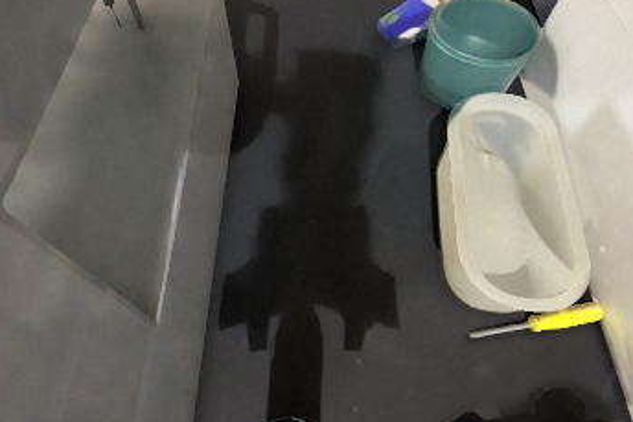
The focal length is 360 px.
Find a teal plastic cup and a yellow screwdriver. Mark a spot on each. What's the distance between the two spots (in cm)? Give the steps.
Teal plastic cup: at (462, 26), depth ~ 38.6 cm
Yellow screwdriver: at (571, 314), depth ~ 27.3 cm
Difference in the image plane ~ 29.6 cm
Depth difference = 38.6 - 27.3 = 11.3 cm
Distance = sqrt(difference in the image plane**2 + depth difference**2) = sqrt(29.6**2 + 11.3**2) = 31.7 cm
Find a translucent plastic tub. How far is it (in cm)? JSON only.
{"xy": [527, 251], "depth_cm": 30.9}
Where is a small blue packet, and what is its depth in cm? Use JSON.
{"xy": [416, 24], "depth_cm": 42.2}
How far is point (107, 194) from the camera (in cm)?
21.5
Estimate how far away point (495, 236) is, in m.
0.32
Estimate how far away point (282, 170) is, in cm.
34.6
